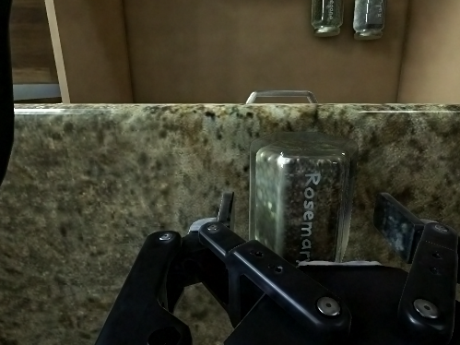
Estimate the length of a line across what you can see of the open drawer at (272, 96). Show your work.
Actual size ≈ 7.2 cm
Opposite edges: (249, 96), (314, 96)
Size in the image = 314 - 249 = 65 px
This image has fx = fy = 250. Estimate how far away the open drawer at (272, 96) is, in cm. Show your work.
Depth = focal length · actual size / size in the image = 250 · 7.2 / 65 = 27.7 cm
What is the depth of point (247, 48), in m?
0.58
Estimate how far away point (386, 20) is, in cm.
56.6
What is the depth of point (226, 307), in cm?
9.8
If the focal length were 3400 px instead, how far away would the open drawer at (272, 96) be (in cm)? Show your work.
Depth = focal length · actual size / size in the image = 3400 · 7.2 / 65 = 376.6 cm
